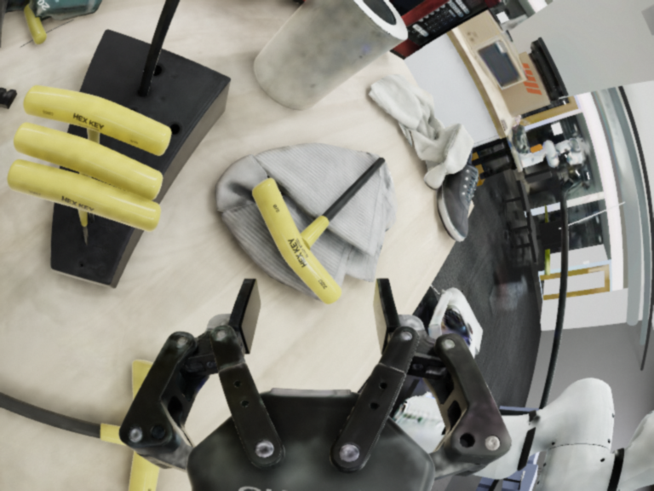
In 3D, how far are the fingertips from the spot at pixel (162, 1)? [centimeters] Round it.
37 centimeters

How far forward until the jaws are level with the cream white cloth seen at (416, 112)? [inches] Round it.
15 inches

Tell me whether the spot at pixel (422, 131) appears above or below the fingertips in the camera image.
above

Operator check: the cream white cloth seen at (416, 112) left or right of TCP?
right

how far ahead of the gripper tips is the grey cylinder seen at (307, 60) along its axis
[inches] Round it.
7 inches

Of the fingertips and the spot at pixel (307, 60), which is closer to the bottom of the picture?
the fingertips

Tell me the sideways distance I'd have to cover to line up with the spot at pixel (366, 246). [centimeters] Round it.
5 centimeters right

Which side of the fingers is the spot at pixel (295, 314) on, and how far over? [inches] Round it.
1 inch left

